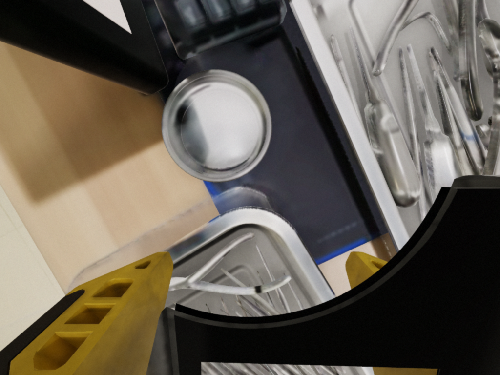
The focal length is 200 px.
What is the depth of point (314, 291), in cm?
15.4
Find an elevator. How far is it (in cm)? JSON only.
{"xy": [376, 112], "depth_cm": 15.5}
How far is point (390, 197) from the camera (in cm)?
15.2
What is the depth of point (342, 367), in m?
0.177
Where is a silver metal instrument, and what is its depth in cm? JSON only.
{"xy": [179, 283], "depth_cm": 17.3}
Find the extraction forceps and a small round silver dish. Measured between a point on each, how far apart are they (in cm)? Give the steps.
Extraction forceps: at (466, 53), depth ≈ 15.0 cm
Small round silver dish: at (226, 117), depth ≈ 16.8 cm
Gap in the image plane ≈ 18.3 cm
Depth gap = 16.8 - 15.0 = 1.8 cm
Distance = sqrt(gap in the image plane^2 + depth gap^2) = sqrt(18.3^2 + 1.8^2) = 18.4 cm
